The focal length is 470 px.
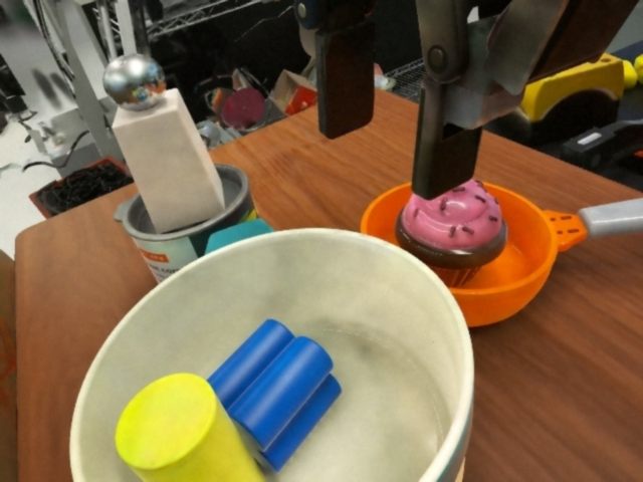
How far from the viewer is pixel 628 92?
1.459ft

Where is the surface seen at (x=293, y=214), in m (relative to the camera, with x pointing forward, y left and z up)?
(0.312, 0.019, 0.018)

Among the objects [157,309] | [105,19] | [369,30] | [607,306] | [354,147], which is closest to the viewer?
[369,30]

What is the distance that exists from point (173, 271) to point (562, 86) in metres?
0.333

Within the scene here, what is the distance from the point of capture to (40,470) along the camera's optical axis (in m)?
0.200

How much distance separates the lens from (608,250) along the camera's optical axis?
0.233 m

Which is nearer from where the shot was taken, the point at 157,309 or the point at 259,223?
the point at 157,309

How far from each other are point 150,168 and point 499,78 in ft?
0.522

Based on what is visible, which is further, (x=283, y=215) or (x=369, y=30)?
(x=283, y=215)

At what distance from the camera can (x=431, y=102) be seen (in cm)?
12.2

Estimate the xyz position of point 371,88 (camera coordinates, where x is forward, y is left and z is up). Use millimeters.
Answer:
(172, -18, 56)

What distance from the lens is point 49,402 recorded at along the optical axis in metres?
0.228

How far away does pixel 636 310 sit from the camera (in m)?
0.203

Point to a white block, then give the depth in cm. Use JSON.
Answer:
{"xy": [178, 173], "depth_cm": 21.3}

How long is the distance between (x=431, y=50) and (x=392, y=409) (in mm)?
135

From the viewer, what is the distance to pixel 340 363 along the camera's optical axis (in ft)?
0.682

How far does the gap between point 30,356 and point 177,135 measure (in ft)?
0.509

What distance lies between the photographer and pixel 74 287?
296 mm
